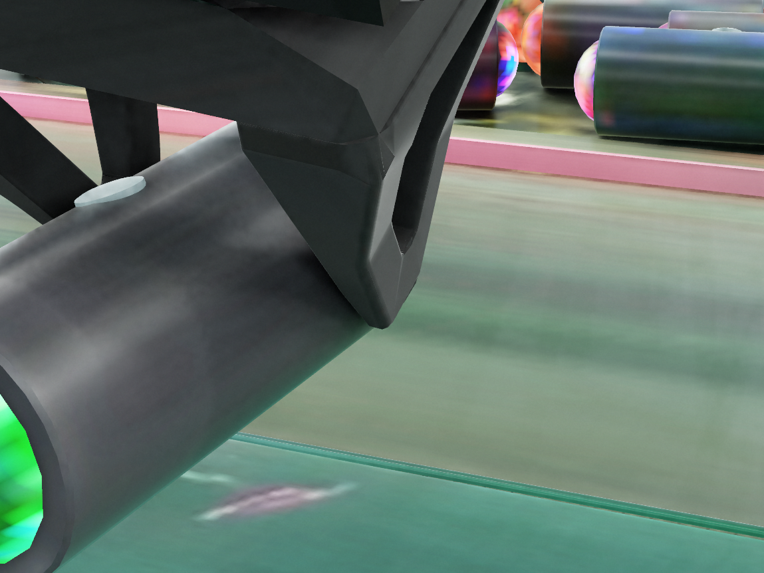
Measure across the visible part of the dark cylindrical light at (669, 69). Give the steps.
Real size: about 4.4 cm
Edges: (668, 139), (670, 28)
Apparent size = sqrt((670 - 668)^2 + (139 - 28)^2) = 111 px
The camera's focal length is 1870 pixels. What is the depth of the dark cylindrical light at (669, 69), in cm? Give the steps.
Distance from the camera = focal length * real size / apparent size = 1870 * 4.4 / 111 = 74.1 cm
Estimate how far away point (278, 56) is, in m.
0.23
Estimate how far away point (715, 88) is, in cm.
72.0
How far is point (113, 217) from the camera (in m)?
0.28
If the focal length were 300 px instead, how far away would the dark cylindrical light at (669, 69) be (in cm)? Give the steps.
Distance from the camera = focal length * real size / apparent size = 300 * 4.4 / 111 = 11.9 cm
